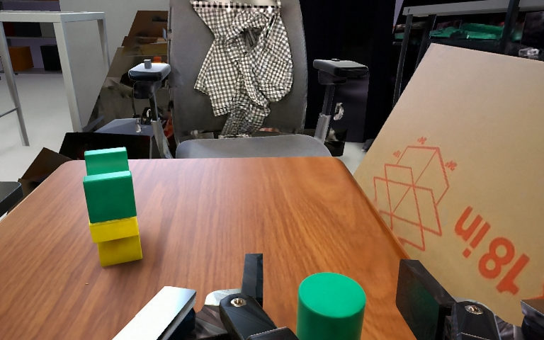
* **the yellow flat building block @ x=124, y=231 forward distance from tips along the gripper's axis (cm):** 9.4
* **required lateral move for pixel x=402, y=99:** right
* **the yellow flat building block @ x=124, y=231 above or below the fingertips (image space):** above
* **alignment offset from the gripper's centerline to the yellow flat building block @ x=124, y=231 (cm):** left 12.1, down 1.5
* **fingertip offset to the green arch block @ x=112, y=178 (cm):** left 12.2, up 2.3, forward 8.6
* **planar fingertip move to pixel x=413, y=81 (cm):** right 16.1, up 8.9
